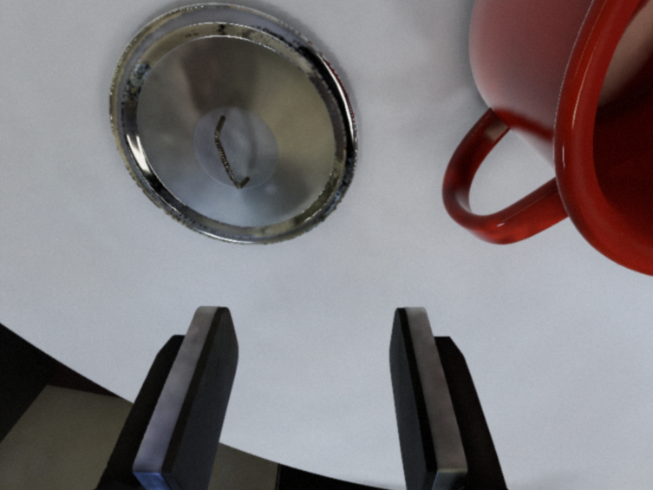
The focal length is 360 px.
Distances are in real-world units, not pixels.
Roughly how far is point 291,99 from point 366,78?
1.14 inches

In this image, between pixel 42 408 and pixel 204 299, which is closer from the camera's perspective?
pixel 204 299

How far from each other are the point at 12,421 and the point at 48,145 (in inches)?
60.52

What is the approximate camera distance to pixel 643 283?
19.0 cm

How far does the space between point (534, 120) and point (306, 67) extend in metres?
0.080

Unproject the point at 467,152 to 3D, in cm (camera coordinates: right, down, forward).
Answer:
(5.0, -3.3, 12.9)

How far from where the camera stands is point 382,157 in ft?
0.498

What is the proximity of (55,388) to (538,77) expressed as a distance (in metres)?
1.879

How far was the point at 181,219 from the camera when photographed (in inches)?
6.69

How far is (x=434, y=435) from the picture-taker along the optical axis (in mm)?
61

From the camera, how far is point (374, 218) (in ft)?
0.560

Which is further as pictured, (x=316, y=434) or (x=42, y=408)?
(x=42, y=408)

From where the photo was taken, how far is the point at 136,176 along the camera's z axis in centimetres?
15.7

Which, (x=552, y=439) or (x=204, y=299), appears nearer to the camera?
(x=204, y=299)

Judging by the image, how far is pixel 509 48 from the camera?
0.089 m

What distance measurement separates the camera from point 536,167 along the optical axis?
0.153 metres

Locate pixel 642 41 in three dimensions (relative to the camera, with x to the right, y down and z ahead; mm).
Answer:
(106, -68, 121)
